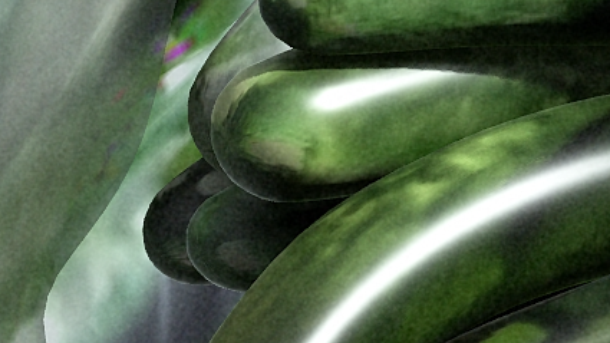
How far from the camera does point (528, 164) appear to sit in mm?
695

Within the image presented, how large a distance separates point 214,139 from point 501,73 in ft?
0.212

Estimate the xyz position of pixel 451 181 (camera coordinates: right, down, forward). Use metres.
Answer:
(0.030, 0.002, 0.688)

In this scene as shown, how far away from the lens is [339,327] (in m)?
0.663

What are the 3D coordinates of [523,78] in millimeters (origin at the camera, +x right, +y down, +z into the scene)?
(46, -20, 717)

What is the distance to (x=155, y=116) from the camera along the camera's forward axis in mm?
814

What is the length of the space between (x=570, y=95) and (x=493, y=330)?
0.065 metres

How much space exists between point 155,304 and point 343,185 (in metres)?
0.163

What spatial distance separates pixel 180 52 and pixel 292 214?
79 millimetres

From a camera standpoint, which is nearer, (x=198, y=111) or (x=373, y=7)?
(x=373, y=7)

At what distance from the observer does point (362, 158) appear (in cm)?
69.4

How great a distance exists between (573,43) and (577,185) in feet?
0.115

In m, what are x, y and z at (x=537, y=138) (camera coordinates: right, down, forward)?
(0.048, -0.007, 0.701)

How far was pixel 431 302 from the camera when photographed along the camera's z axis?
67.6 cm

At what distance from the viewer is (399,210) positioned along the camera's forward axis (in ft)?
2.233

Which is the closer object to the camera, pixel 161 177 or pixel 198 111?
pixel 198 111

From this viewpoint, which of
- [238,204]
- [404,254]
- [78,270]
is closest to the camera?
[404,254]

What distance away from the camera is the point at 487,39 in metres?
0.703

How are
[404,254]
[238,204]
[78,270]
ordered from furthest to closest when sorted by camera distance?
[78,270], [238,204], [404,254]

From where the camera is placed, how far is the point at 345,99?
69.1 cm

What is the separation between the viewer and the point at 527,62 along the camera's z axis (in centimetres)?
71.8

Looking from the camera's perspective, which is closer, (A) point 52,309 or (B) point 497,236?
(B) point 497,236

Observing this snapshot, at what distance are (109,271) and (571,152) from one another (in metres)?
0.173
